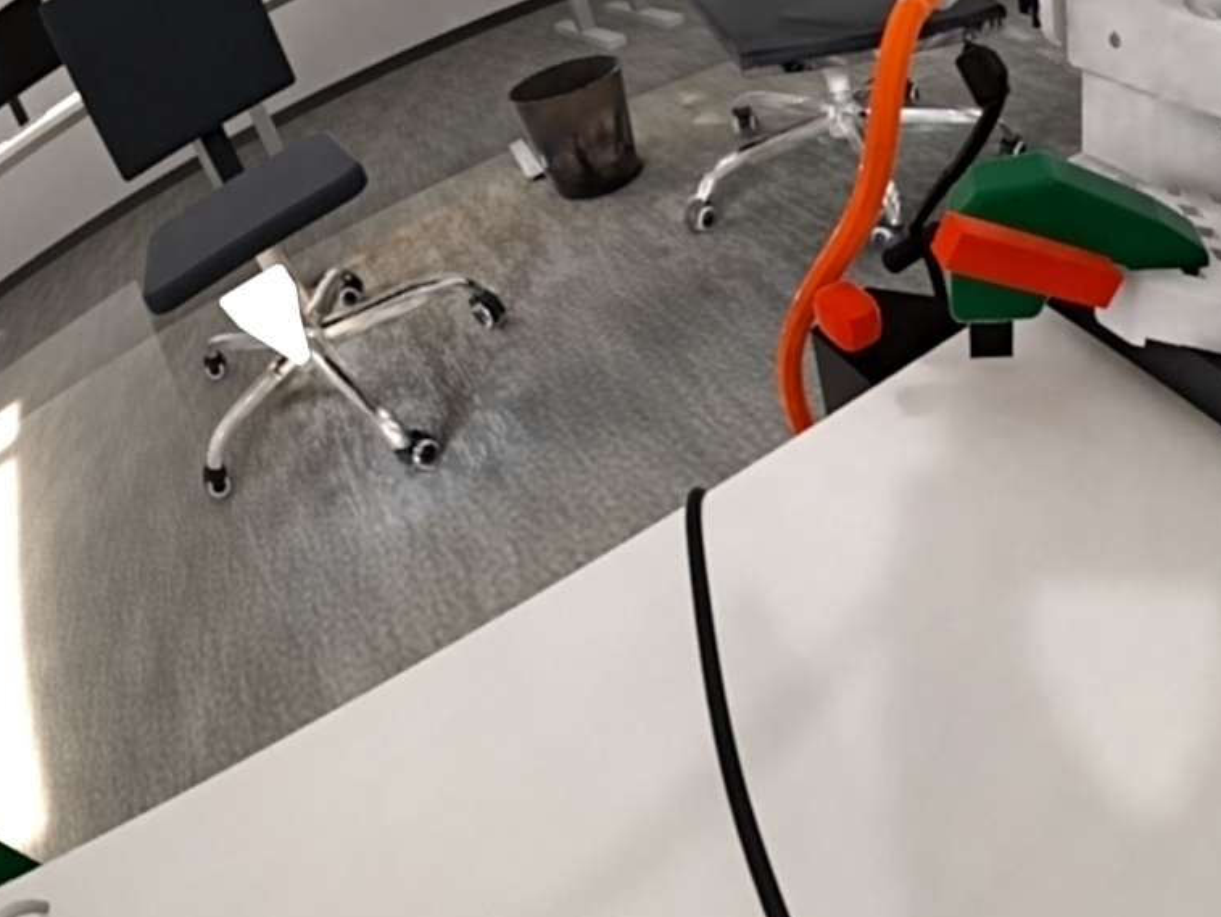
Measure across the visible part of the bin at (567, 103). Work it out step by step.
Real span ≈ 26.1 cm
Opposite edges: (533, 149), (627, 102)
Span in the image = √((627 - 533)² + (149 - 102)²) = 105 px
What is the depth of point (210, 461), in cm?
133.7
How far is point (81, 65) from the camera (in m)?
1.18
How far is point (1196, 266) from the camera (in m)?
0.14
